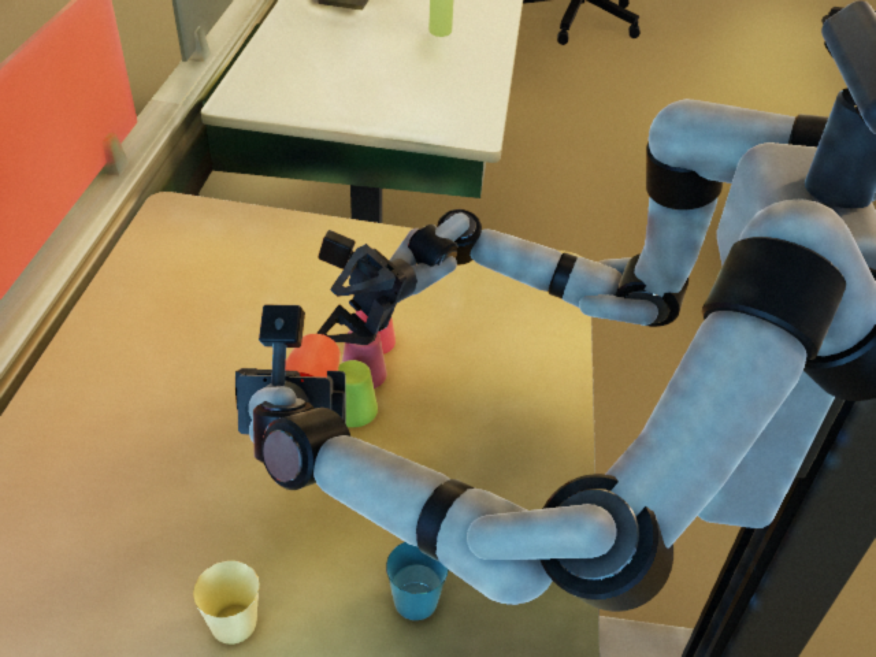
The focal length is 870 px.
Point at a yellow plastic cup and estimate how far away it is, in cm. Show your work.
Location: (216, 586)
Edges: (225, 561), (225, 642)
Size in pixels = 642 - 561 = 81 px
Real size ≈ 9.7 cm
Distance = focal length × real size / size in pixels = 870 × 9.7 / 81 = 104.2 cm
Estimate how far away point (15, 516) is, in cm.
117.8
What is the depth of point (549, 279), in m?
1.215
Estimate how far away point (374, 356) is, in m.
1.351
